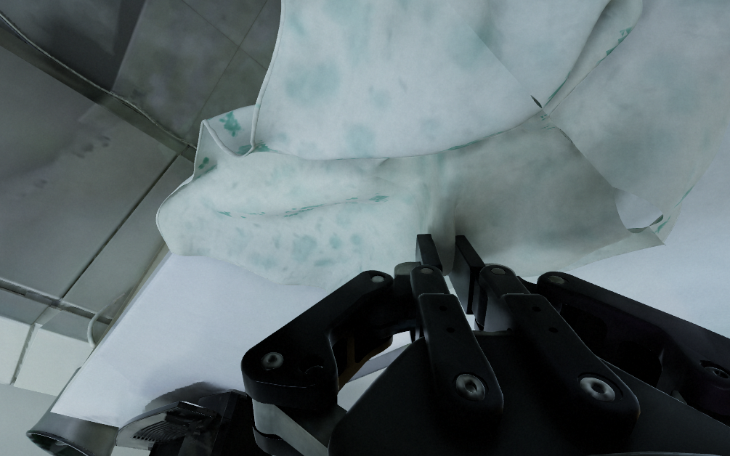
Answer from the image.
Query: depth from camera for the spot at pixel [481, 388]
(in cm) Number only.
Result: 6.6
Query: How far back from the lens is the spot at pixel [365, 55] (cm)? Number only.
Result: 12.8
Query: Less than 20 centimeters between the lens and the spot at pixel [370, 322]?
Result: yes
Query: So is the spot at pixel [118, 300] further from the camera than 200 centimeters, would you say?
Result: no
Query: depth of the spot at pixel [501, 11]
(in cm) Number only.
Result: 10.8
